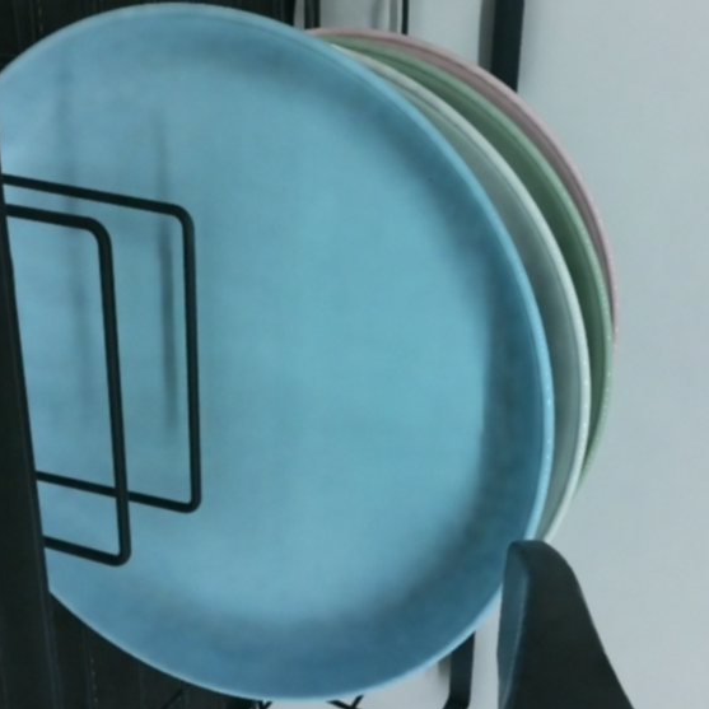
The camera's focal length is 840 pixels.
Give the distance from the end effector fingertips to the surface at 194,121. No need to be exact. Around 15 centimetres.
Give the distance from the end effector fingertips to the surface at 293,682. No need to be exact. Around 14 centimetres.
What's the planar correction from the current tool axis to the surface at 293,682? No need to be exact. 5 centimetres to the left; 9 centimetres down.
